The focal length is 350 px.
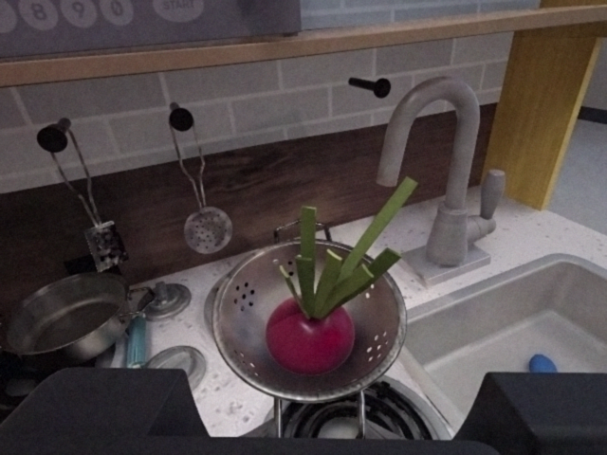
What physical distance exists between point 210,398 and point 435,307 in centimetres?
21.9

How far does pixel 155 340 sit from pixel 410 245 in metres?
0.303

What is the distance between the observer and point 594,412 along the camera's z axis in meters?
0.042

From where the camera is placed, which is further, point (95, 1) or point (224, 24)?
point (224, 24)

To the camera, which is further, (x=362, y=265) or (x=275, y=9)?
(x=275, y=9)

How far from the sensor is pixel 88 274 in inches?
13.45

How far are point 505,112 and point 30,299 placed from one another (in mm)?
606

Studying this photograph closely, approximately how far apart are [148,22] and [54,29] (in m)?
0.041

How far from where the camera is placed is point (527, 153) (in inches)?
18.63

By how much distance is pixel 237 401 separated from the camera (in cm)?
26.8

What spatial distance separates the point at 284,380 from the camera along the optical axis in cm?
16.9

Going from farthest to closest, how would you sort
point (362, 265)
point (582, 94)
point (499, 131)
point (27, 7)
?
point (499, 131), point (582, 94), point (27, 7), point (362, 265)

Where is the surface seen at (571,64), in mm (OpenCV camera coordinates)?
(309, -187, 398)

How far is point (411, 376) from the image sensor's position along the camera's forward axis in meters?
0.274

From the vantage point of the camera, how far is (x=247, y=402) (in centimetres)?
26.7

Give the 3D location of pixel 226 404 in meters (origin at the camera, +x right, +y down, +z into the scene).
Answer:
(-0.060, 0.136, 0.266)

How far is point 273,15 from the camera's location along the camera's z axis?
19.3 cm
